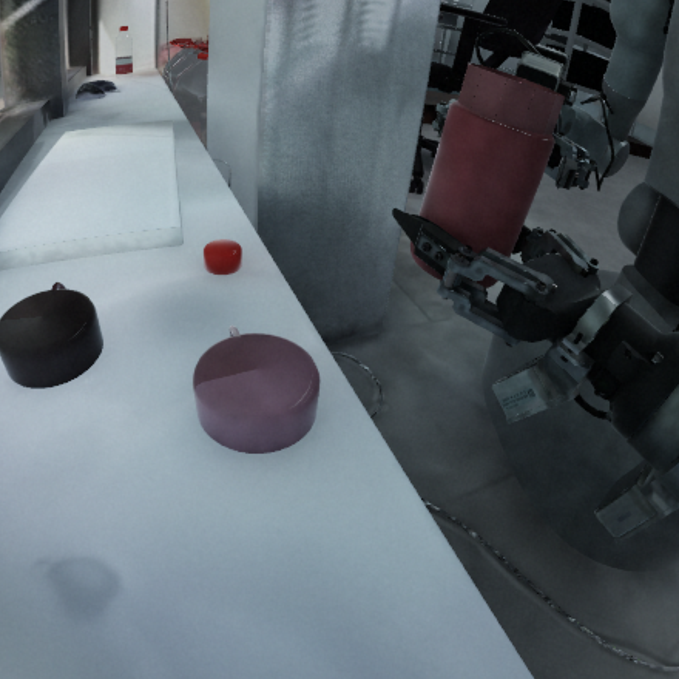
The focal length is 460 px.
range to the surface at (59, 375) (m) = 0.237
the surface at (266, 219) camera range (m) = 0.668
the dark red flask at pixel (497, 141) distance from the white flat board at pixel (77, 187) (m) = 0.431
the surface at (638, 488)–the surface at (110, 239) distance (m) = 0.427
